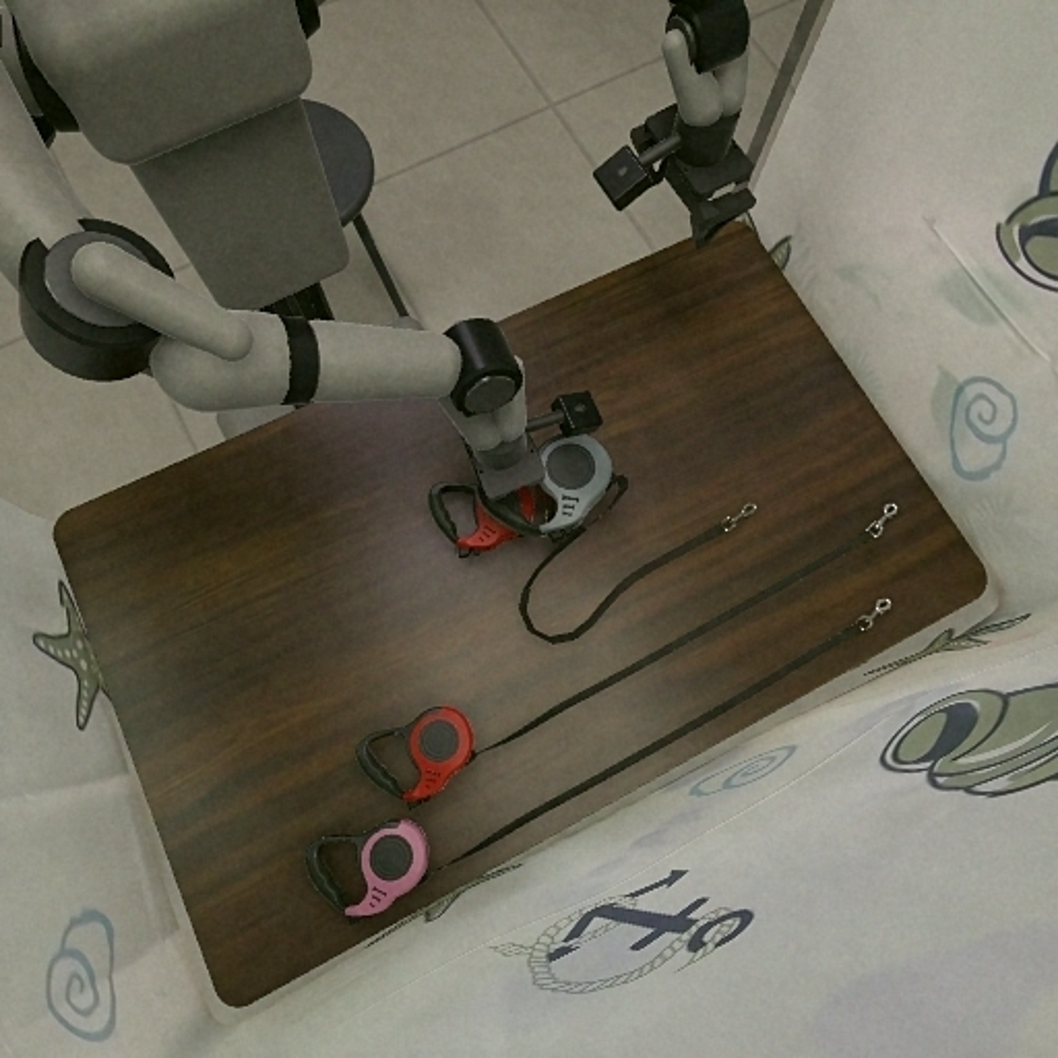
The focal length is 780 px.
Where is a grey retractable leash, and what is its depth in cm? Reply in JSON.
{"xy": [583, 478], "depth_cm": 87.7}
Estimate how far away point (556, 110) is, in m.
2.07
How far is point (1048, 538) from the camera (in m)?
0.86
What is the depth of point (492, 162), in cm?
201.4
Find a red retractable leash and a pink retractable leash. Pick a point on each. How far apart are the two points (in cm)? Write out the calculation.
Red retractable leash: at (426, 742), depth ≈ 85.2 cm
Pink retractable leash: at (385, 879), depth ≈ 81.2 cm
Offset across the image ≈ 13.6 cm
Depth offset = 85.2 − 81.2 = 4.0 cm
Straight-line distance = √(offset across the image² + depth offset²) = √(13.6² + 4.0²) = 14.2 cm
